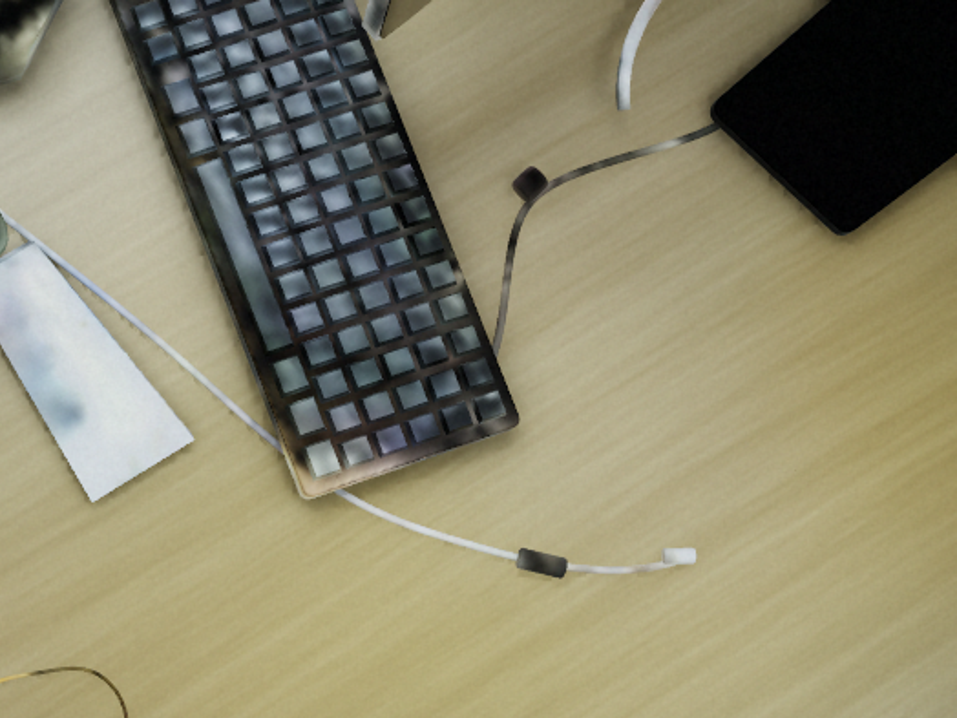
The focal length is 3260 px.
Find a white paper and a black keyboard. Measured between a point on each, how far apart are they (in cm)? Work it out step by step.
White paper: pixel (112, 404), depth ≈ 180.1 cm
Black keyboard: pixel (324, 298), depth ≈ 180.7 cm
Difference across the image ≈ 13.1 cm
Depth difference = 180.7 - 180.1 = 0.6 cm
Total distance = √(difference across the image² + depth difference²) = √(13.1² + 0.6²) = 13.1 cm
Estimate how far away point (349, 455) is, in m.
1.790
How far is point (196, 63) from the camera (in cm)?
181.4
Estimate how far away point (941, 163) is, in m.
1.869
